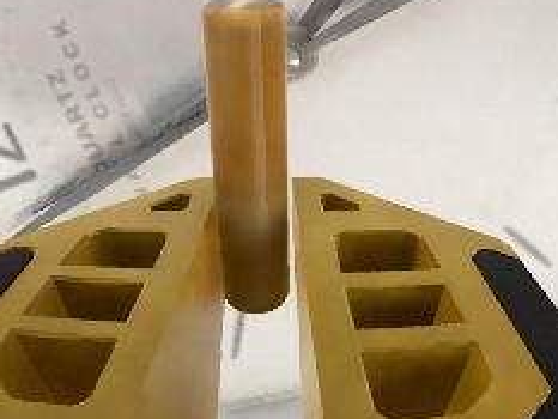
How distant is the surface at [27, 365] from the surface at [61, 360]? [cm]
0.4 cm

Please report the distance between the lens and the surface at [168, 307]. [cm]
6.2 cm

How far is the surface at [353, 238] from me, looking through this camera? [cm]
7.8 cm

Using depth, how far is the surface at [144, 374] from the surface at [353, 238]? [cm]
3.5 cm

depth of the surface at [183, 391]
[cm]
6.8 cm

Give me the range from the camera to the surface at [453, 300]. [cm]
6.2 cm

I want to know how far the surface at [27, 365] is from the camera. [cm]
6.0 cm

